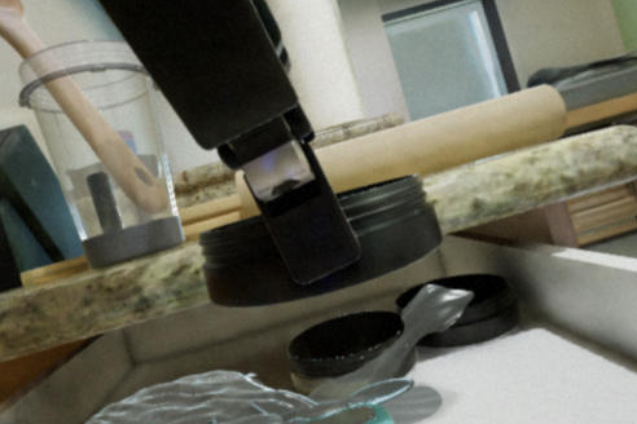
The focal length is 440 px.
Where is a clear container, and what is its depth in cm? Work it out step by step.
Pixel: (106, 133)
Edges: (54, 166), (161, 131)
Size in the image = √((161 − 54)² + (166 − 131)²) = 113 px
Actual size ≈ 8.1 cm
Distance from the camera = focal length × actual size ÷ size in the image = 440 × 8.1 ÷ 113 = 31.5 cm
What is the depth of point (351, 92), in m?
0.765
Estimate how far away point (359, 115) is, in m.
0.766
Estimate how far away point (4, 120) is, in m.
1.716
